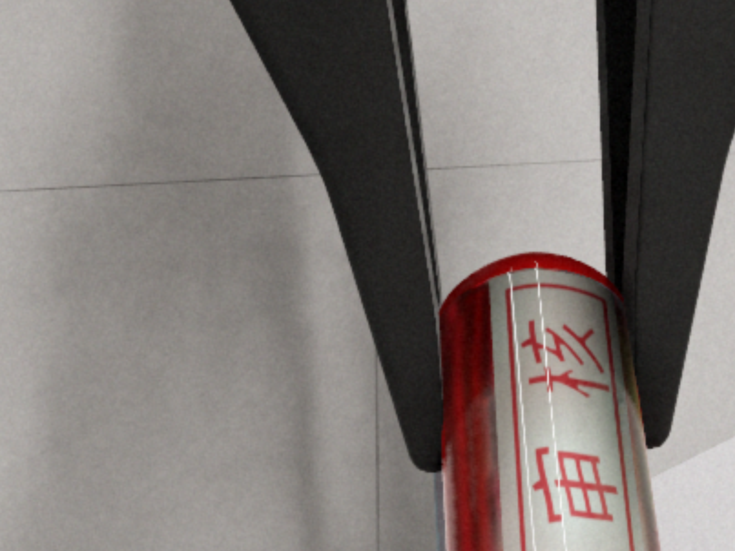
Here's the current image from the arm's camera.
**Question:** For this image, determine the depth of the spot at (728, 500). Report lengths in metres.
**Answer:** 0.23 metres, roughly.

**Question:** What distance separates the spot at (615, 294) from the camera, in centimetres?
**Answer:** Looks like 13 centimetres.

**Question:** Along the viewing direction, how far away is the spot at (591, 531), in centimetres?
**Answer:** It's roughly 11 centimetres from the lens.

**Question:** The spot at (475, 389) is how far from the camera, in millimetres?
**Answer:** Roughly 122 millimetres.

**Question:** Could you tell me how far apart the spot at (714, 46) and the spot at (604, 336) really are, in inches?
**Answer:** 1 inch or so.

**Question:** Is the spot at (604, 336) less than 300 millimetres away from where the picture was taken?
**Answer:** Yep

